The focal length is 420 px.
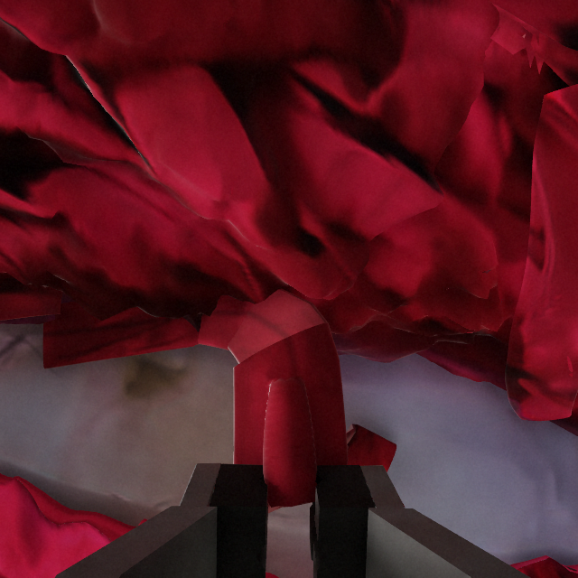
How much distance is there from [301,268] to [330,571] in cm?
7.0

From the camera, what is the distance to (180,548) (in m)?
0.061

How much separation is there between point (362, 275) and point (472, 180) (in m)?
0.047

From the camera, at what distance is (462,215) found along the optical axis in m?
0.126

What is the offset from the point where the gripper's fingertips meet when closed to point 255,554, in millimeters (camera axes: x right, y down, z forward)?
(-6, 1, -19)

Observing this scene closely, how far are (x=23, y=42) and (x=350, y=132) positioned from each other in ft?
0.312

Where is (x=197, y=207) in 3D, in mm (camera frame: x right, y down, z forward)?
(-26, -23, 116)

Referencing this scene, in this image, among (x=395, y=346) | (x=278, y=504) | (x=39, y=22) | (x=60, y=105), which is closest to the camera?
(x=278, y=504)

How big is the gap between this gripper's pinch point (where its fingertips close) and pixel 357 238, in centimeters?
6.9

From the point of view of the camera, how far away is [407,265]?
0.123 meters

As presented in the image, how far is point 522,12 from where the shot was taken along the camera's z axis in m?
0.101

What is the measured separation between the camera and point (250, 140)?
108 millimetres

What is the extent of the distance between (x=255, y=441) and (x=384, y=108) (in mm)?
92

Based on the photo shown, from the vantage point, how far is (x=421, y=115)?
0.114 m

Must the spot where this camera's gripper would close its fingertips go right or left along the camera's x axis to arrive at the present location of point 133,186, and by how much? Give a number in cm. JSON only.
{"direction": "left", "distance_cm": 4.9}

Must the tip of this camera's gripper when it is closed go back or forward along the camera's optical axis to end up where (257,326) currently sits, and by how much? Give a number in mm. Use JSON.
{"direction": "forward", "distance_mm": 35}

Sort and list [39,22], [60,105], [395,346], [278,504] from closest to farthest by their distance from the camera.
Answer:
[278,504]
[39,22]
[60,105]
[395,346]

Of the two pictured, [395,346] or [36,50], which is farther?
[395,346]

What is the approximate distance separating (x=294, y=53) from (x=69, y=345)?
13.7 cm

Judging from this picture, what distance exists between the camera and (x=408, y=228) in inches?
4.78

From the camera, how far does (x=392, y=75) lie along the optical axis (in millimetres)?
114

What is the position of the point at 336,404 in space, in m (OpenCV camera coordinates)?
(0.011, 0.027, 0.096)

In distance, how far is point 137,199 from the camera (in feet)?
0.434

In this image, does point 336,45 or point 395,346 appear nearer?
point 336,45

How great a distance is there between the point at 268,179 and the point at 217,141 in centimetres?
1.6

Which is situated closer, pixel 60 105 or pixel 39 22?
pixel 39 22

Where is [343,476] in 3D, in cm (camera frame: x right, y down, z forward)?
(1.0, 3.6, 7.9)
